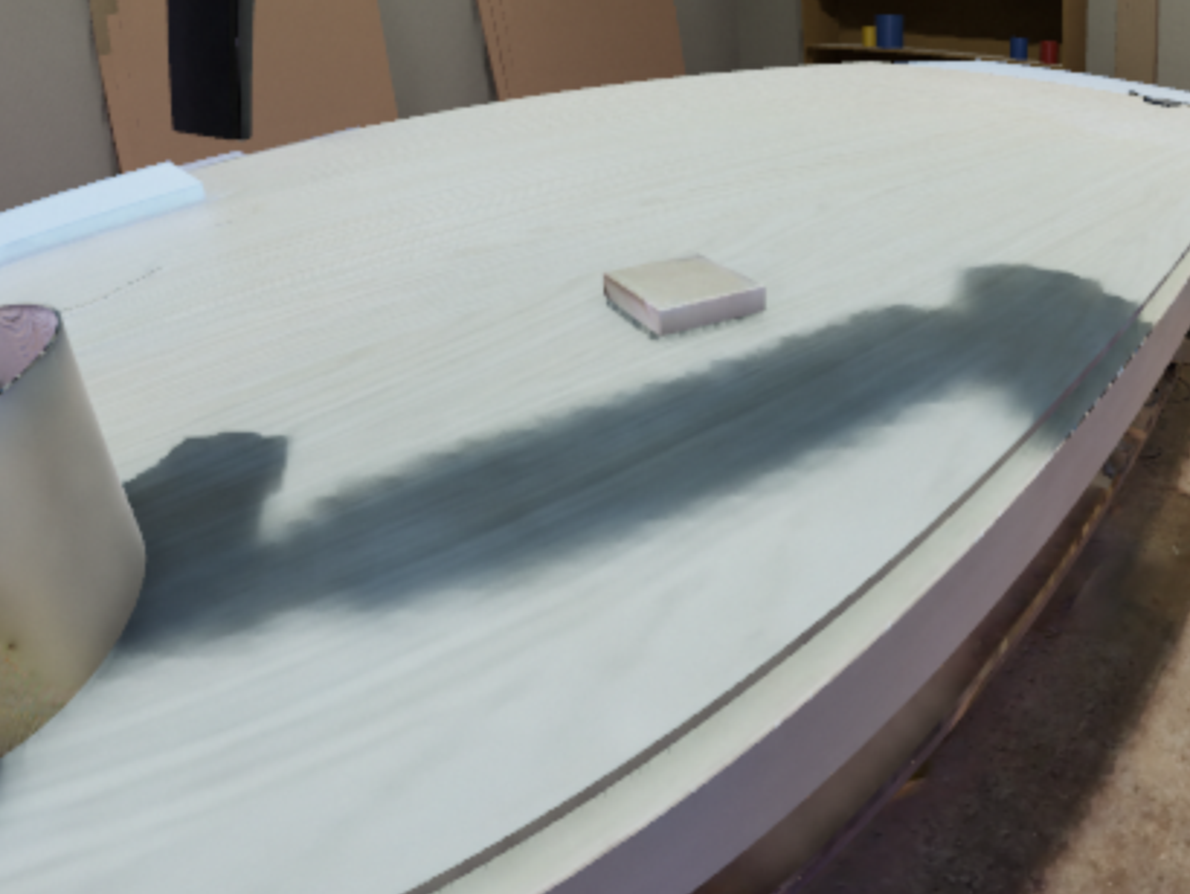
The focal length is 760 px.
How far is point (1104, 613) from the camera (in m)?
1.205
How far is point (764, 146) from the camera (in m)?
0.591
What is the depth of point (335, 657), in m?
0.136
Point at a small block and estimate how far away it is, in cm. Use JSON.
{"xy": [721, 288], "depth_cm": 26.8}
